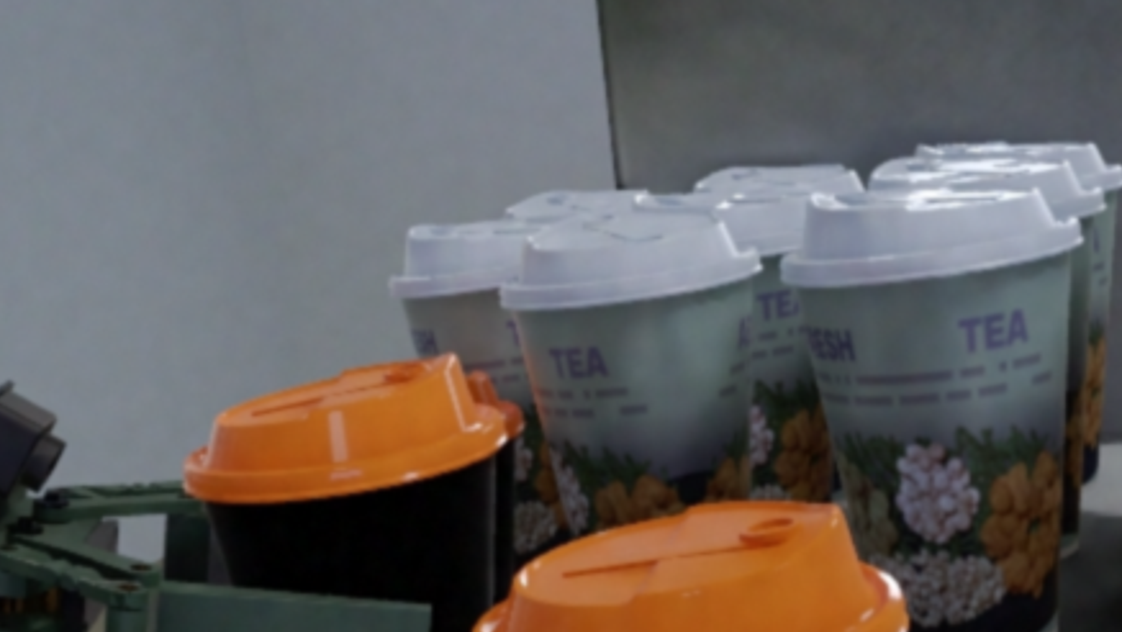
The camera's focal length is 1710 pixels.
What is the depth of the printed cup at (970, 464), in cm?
52.4
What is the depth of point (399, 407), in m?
0.46
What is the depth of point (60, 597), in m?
0.48
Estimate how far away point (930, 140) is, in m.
0.80
